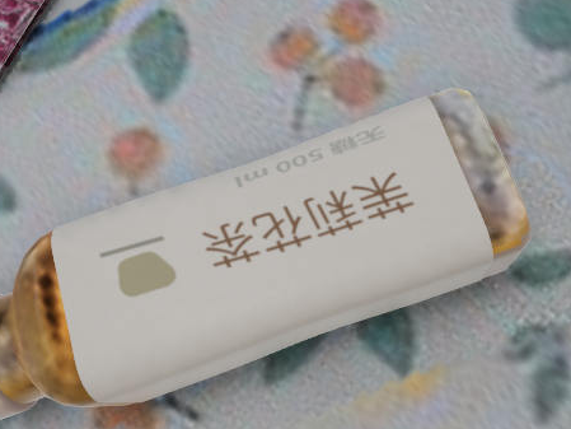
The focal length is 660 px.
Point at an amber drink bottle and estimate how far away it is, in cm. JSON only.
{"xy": [113, 313], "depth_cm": 19.3}
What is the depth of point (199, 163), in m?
0.26
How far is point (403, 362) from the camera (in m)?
0.23
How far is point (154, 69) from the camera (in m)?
0.28
